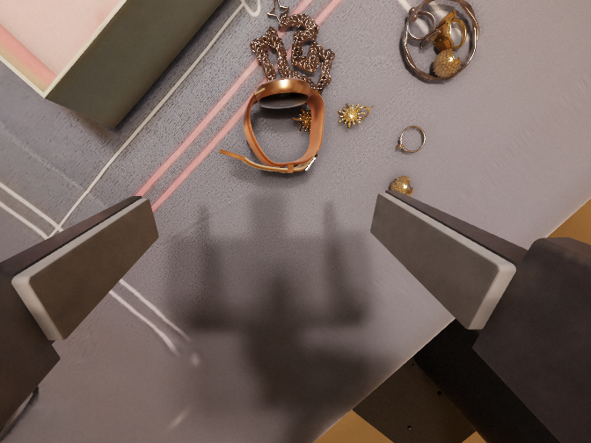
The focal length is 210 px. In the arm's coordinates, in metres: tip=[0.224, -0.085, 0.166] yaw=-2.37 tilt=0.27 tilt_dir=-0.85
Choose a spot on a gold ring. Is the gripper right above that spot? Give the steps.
Gold ring: at (446, 33)
Spot straight below the gripper: (262, 201)
Gap right in the image: about 0.130 m
Gap up in the image: about 0.114 m
Image right, in the arm's axes = (cos(yaw), sin(yaw)) = (cos(-2.37), sin(-2.37)) = (-0.717, -0.697)
Image up, in the arm's axes = (-sin(yaw), cos(yaw)) = (0.697, -0.717)
Move = gap right * image right + gap up * image up = 0.130 * (-0.717, -0.697) + 0.114 * (0.697, -0.717) = (-0.014, -0.172) m
Goal = tip + move = (0.224, -0.085) + (-0.014, -0.172) = (0.210, -0.257) m
Distance to move = sqrt((-0.014)^2 + (-0.172)^2) = 0.173 m
Lined up (within 0.02 m)? 0.173 >= 0.02, so no
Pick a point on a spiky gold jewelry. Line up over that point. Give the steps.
Spiky gold jewelry: at (352, 115)
Spot straight below the gripper: (262, 201)
Gap right in the image: about 0.068 m
Gap up in the image: about 0.062 m
Image right, in the arm's axes = (cos(yaw), sin(yaw)) = (cos(-2.37), sin(-2.37)) = (-0.717, -0.697)
Image up, in the arm's axes = (-sin(yaw), cos(yaw)) = (0.697, -0.717)
Move = gap right * image right + gap up * image up = 0.068 * (-0.717, -0.697) + 0.062 * (0.697, -0.717) = (-0.006, -0.092) m
Goal = tip + move = (0.224, -0.085) + (-0.006, -0.092) = (0.218, -0.177) m
Distance to move = sqrt((-0.006)^2 + (-0.092)^2) = 0.092 m
Already lined up (within 0.02 m)? 0.092 >= 0.02, so no
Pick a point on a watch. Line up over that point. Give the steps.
Watch: at (276, 89)
Spot straight below the gripper: (262, 201)
Gap right in the image: about 0.010 m
Gap up in the image: about 0.069 m
Image right, in the arm's axes = (cos(yaw), sin(yaw)) = (cos(-2.37), sin(-2.37)) = (-0.717, -0.697)
Image up, in the arm's axes = (-sin(yaw), cos(yaw)) = (0.697, -0.717)
Move = gap right * image right + gap up * image up = 0.010 * (-0.717, -0.697) + 0.069 * (0.697, -0.717) = (0.041, -0.056) m
Goal = tip + move = (0.224, -0.085) + (0.041, -0.056) = (0.265, -0.141) m
Distance to move = sqrt(0.041^2 + (-0.056)^2) = 0.069 m
Already lined up (within 0.02 m)? 0.069 >= 0.02, so no
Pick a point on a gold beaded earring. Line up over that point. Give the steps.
Gold beaded earring: at (448, 68)
Spot straight below the gripper: (262, 201)
Gap right in the image: about 0.133 m
Gap up in the image: about 0.091 m
Image right, in the arm's axes = (cos(yaw), sin(yaw)) = (cos(-2.37), sin(-2.37)) = (-0.717, -0.697)
Image up, in the arm's axes = (-sin(yaw), cos(yaw)) = (0.697, -0.717)
Move = gap right * image right + gap up * image up = 0.133 * (-0.717, -0.697) + 0.091 * (0.697, -0.717) = (-0.032, -0.158) m
Goal = tip + move = (0.224, -0.085) + (-0.032, -0.158) = (0.192, -0.243) m
Distance to move = sqrt((-0.032)^2 + (-0.158)^2) = 0.161 m
Already lined up (within 0.02 m)? 0.161 >= 0.02, so no
